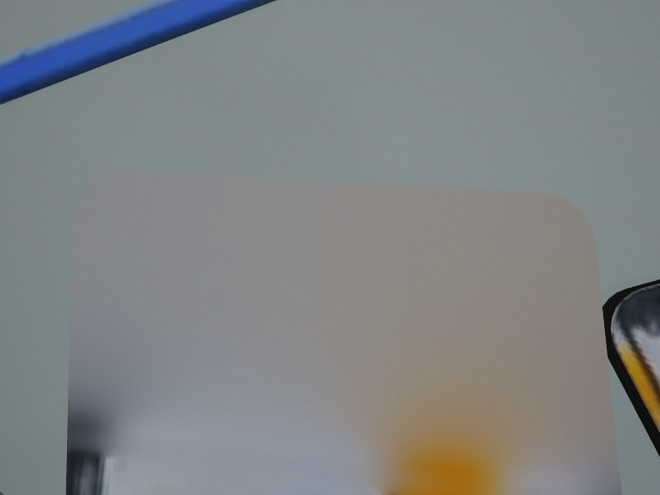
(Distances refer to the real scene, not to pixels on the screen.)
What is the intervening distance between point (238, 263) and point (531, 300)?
4.4cm

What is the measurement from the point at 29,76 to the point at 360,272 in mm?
103

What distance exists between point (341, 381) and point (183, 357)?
2.4 centimetres

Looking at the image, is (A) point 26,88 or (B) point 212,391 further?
(A) point 26,88

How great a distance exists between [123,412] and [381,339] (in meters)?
0.039

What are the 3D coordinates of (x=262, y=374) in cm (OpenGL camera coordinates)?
(-1.0, -1.9, -9.5)

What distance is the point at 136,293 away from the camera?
0.317 feet

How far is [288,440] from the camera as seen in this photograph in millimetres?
93

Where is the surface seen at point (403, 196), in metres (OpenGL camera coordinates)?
(0.011, 0.008, -0.098)

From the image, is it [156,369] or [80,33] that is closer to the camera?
[156,369]

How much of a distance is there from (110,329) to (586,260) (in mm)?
72

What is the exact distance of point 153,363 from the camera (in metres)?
0.095

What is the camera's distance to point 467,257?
0.317 feet

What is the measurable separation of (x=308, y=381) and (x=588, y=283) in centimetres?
4.4

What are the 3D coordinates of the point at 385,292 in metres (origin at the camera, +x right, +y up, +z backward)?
(0.008, -0.007, -0.096)

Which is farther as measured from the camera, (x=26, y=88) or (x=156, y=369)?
(x=26, y=88)

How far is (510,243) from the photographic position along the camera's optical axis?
3.82 inches

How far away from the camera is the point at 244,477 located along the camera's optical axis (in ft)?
0.303

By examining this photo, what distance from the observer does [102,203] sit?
3.89 inches

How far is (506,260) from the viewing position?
0.317ft

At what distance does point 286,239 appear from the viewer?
98 mm
